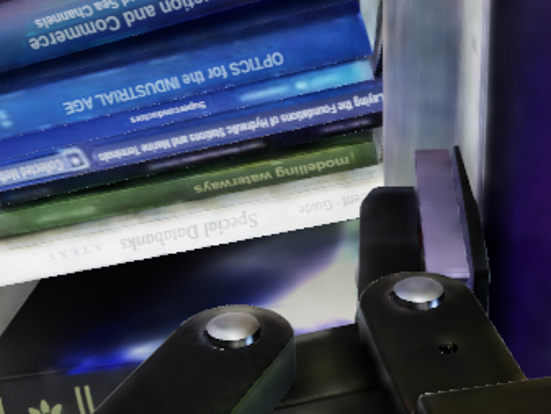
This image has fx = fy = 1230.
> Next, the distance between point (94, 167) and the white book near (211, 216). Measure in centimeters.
Best guess: 6.3 centimeters.
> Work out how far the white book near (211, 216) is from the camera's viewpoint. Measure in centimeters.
Around 59.8 centimeters.
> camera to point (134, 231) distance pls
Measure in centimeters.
Looks like 60.8 centimeters.
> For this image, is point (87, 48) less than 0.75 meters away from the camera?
yes
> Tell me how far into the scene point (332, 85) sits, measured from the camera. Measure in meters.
0.563 meters, roughly.
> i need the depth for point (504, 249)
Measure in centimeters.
Its depth is about 13.4 centimeters.
